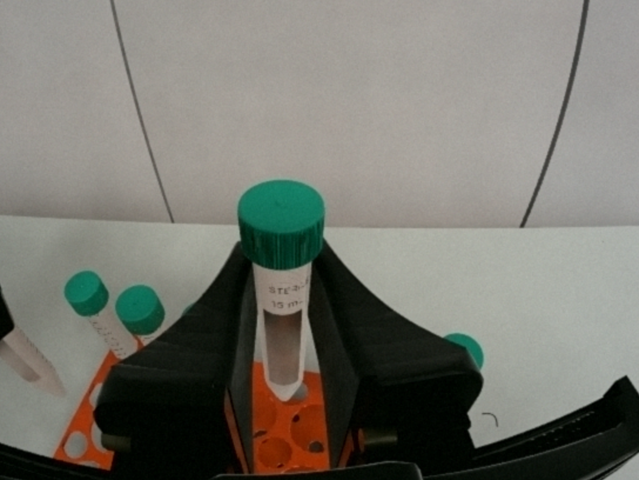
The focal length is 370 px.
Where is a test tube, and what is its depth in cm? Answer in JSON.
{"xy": [287, 286], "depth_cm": 9.9}
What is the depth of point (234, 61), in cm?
29.8
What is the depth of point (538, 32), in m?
0.229
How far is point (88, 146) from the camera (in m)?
0.380
